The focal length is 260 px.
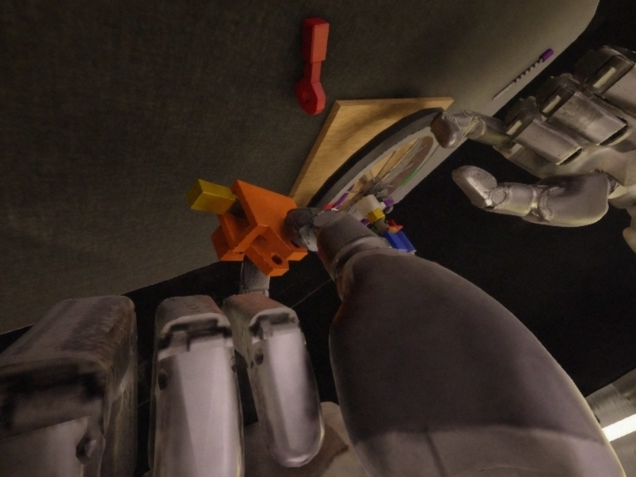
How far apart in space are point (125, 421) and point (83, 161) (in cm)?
15.5

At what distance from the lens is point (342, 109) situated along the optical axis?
249 millimetres

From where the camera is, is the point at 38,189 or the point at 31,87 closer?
the point at 31,87

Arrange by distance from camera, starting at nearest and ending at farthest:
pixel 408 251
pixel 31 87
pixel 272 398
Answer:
pixel 272 398
pixel 31 87
pixel 408 251

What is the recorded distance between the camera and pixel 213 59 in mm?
147

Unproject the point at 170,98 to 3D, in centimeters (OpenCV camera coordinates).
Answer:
(-8.7, -8.2, 15.1)

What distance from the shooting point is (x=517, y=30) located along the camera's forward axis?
36.9 cm

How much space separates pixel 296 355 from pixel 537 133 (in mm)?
210

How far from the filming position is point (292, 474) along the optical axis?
0.198ft

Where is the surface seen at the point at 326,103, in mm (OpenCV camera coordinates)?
(8, -127, 242)

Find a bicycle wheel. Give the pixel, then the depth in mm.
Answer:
(354, 149), 340 mm

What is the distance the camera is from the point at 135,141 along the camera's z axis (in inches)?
6.25

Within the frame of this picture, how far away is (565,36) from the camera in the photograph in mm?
545

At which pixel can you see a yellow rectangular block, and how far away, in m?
(203,194), 0.113 m

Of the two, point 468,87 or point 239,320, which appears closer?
point 239,320

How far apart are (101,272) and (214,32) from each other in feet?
0.757

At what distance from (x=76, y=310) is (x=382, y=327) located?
0.065 meters

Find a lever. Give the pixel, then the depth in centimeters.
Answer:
(317, 42), 16.4 centimeters

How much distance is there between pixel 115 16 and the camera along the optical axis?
0.109 metres

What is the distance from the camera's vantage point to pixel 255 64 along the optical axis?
0.544 ft
